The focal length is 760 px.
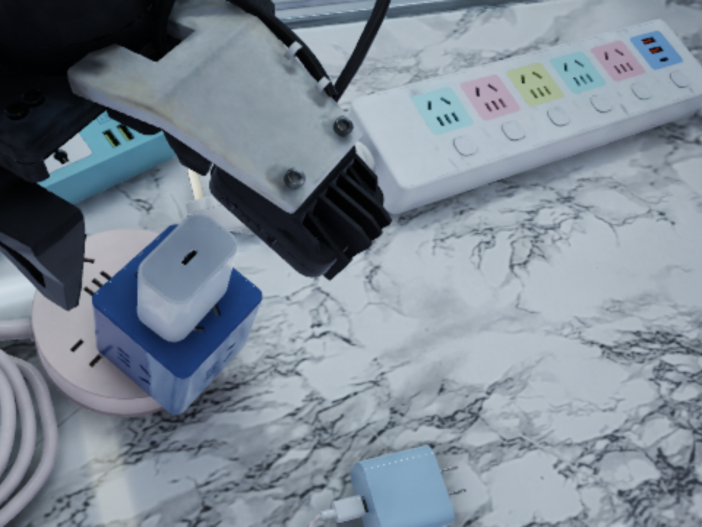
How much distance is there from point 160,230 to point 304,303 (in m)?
0.100

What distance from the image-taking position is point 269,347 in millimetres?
446

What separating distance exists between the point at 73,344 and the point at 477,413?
23.7 centimetres

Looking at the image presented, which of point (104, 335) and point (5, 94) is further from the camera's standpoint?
point (104, 335)

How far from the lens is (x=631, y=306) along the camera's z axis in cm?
52.9

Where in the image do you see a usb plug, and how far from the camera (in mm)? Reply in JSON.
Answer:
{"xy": [357, 510], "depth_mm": 399}

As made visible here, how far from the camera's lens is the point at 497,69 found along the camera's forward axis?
56.0 centimetres

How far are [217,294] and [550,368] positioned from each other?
0.244m

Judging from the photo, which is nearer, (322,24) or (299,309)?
(299,309)

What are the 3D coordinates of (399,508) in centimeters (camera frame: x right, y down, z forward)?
(2.5, 12.7, 39.5)

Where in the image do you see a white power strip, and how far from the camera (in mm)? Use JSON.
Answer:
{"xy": [464, 114], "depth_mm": 531}

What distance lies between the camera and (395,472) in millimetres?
403

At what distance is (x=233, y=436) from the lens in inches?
16.39

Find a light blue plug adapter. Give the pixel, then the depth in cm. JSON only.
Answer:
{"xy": [392, 476], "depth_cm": 40.2}

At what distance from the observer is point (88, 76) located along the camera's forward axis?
20.3 cm

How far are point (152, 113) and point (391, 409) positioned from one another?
29.1 centimetres

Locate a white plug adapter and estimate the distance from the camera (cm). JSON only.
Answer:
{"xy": [164, 286], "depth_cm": 30.6}

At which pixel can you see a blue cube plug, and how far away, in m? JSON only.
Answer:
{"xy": [129, 338], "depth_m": 0.340}

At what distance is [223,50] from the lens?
0.212 metres

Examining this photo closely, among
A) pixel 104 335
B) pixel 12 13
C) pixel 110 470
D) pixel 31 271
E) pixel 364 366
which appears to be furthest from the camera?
pixel 364 366

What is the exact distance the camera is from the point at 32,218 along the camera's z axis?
218 millimetres

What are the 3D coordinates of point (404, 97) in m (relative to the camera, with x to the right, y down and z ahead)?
(0.036, -0.114, 0.524)
